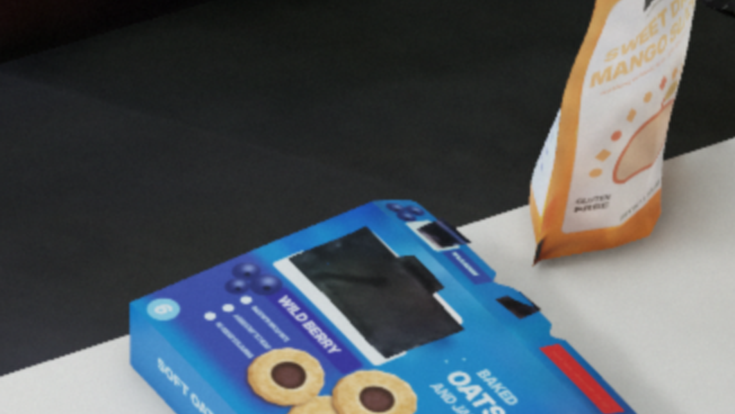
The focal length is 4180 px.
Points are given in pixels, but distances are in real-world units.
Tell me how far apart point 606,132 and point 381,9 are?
2.059 feet

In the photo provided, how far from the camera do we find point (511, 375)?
2.000 metres

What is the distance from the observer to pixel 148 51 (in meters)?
2.642

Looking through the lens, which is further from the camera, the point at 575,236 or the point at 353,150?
the point at 353,150

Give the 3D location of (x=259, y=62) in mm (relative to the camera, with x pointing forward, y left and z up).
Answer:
(2639, 68, 91)

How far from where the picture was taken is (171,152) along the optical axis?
2568 mm

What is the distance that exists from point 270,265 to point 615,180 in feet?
0.604

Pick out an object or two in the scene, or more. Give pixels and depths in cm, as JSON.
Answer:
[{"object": "blue snack box", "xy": [356, 324], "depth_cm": 202.0}]

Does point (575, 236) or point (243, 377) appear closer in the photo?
point (243, 377)

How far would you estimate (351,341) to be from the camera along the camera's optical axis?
201.1 cm

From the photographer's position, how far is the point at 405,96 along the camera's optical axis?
2620 mm

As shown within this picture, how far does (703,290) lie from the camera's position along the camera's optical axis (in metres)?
2.118

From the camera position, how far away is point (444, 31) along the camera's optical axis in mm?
2672

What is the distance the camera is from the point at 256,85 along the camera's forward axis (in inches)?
103.19

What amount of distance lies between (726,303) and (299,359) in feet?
0.797

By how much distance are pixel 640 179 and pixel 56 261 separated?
49.1cm

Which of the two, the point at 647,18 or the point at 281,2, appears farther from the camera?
the point at 281,2

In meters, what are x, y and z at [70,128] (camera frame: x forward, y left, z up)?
(2.580, 0.183, 0.048)
